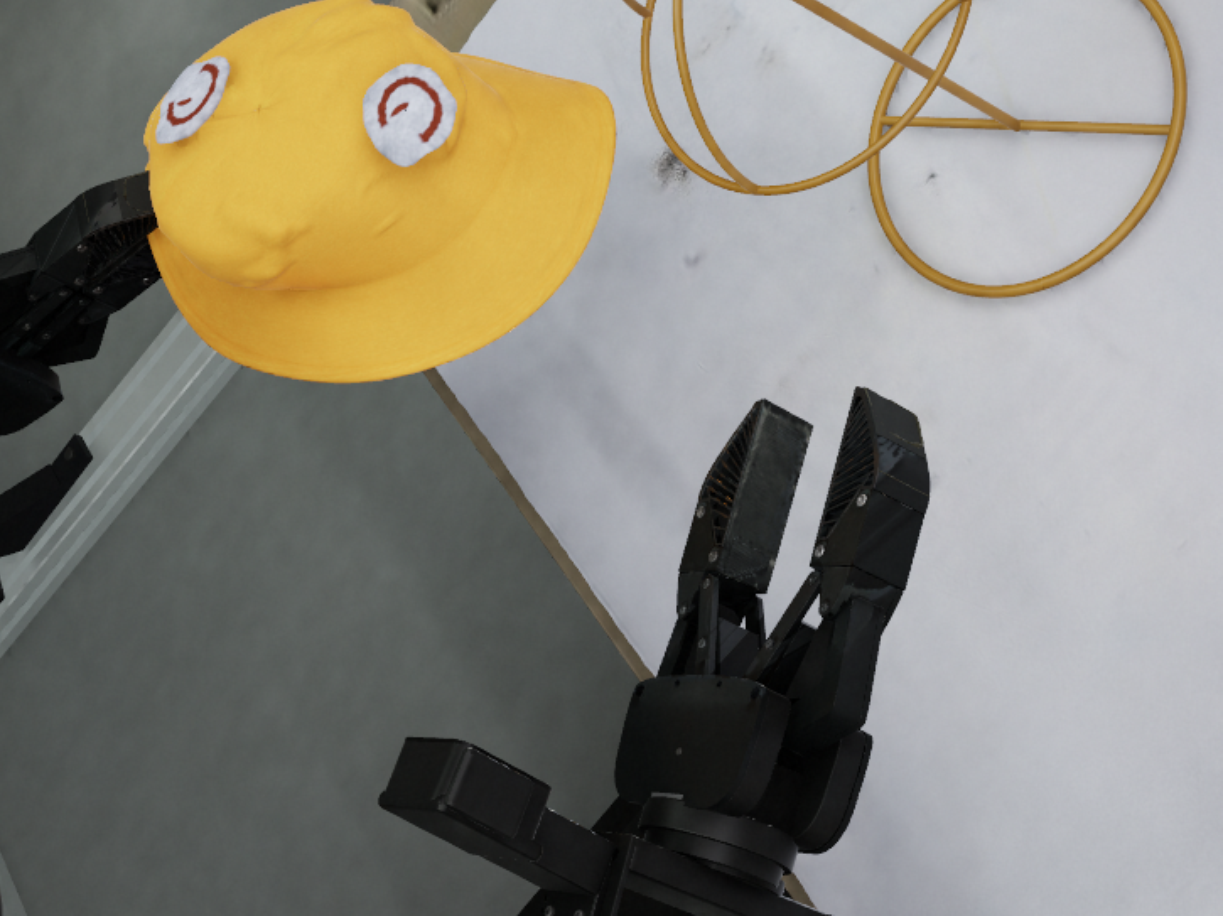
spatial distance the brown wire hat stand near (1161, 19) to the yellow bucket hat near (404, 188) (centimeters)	34.0
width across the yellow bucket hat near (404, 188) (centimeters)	19.5
